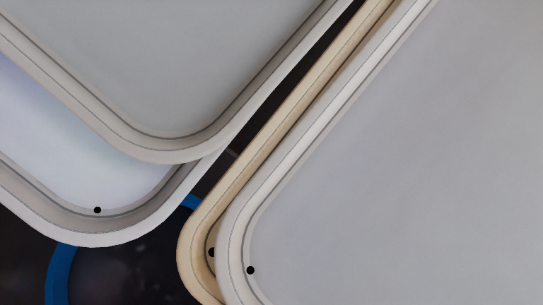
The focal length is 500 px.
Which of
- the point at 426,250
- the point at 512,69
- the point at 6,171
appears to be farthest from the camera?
the point at 512,69

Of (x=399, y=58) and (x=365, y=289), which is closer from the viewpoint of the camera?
(x=365, y=289)

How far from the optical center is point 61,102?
330mm

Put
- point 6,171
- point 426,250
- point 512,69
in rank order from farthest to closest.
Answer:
point 512,69 > point 426,250 > point 6,171

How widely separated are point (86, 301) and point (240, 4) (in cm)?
64.3

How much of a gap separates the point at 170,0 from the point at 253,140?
0.121 metres

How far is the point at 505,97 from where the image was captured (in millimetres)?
394

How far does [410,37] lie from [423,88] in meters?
0.043

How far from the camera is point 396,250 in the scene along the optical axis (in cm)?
36.7

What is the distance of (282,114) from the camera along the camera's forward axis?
35.2 centimetres

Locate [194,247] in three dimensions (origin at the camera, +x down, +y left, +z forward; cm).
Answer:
(6.5, 5.3, 34.0)

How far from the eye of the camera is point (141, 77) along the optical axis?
14.12 inches

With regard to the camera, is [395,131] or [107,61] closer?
[107,61]

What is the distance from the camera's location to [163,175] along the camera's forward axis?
14.17 inches

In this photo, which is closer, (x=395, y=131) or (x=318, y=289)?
(x=318, y=289)

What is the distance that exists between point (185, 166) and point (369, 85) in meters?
0.154

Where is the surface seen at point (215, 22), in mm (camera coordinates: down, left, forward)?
(-96, 41, 366)

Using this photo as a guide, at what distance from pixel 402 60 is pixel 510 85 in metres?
0.089

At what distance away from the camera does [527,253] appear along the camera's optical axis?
0.376 m

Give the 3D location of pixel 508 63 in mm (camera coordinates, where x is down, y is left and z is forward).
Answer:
(-71, -190, 399)

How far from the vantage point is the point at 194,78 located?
1.189 ft

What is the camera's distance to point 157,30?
0.362 meters

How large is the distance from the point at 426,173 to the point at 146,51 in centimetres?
22.8
